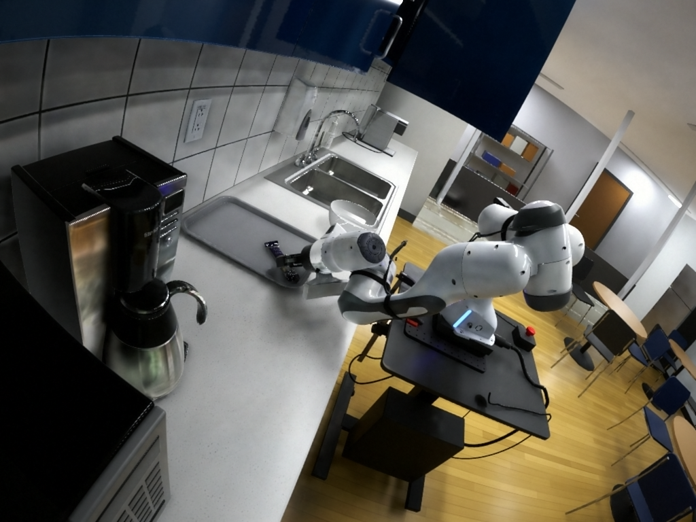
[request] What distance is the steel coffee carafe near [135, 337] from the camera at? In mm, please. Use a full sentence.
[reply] The estimated depth of the steel coffee carafe near [135, 337] from the camera is 430 mm.
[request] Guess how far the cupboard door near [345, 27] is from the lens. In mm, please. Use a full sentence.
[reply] Seen from the camera, the cupboard door near [345, 27] lies at a depth of 424 mm.
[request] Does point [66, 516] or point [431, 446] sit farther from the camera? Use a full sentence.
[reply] In terms of distance to the camera, between point [66, 516] and point [431, 446] the larger belongs to point [431, 446].
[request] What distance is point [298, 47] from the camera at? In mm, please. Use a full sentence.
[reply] The depth of point [298, 47] is 337 mm.
